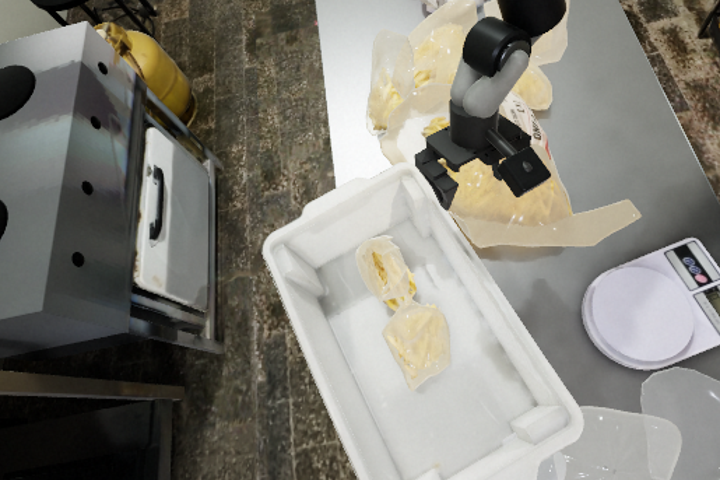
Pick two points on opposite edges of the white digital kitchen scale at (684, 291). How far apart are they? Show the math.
Physical size ≈ 15.8 cm
Edges: (643, 256), (684, 358)
Size in the image = √((684 - 643)² + (358 - 256)²) = 110 px
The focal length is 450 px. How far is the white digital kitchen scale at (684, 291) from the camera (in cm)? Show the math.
Depth = focal length × physical size / size in the image = 450 × 15.8 / 110 = 64.6 cm
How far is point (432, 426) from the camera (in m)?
0.696
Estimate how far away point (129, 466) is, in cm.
136.8
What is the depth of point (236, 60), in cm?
224.9
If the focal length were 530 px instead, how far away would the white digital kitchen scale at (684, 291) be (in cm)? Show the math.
Depth = focal length × physical size / size in the image = 530 × 15.8 / 110 = 76.1 cm
